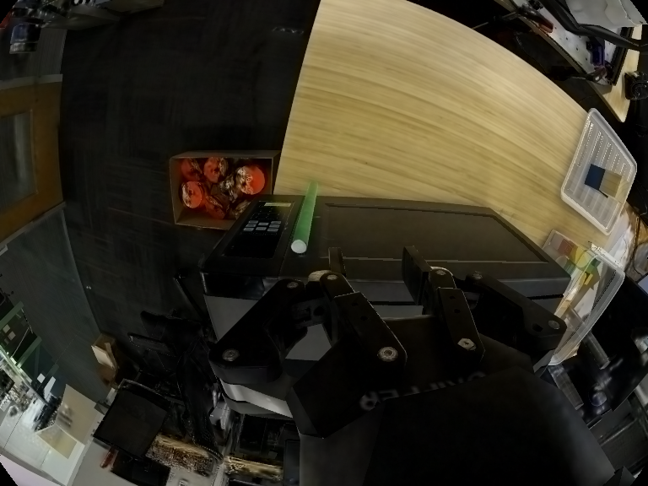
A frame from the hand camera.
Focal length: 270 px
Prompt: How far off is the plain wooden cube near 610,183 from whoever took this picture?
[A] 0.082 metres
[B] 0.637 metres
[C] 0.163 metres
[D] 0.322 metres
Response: D

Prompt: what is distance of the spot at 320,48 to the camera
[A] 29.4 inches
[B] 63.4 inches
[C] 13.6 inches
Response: C

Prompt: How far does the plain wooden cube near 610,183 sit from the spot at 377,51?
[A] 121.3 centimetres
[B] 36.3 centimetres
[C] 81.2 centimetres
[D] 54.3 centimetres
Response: D

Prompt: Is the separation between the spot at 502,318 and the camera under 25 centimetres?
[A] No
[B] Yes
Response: B

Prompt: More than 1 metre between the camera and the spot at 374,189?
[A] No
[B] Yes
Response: A

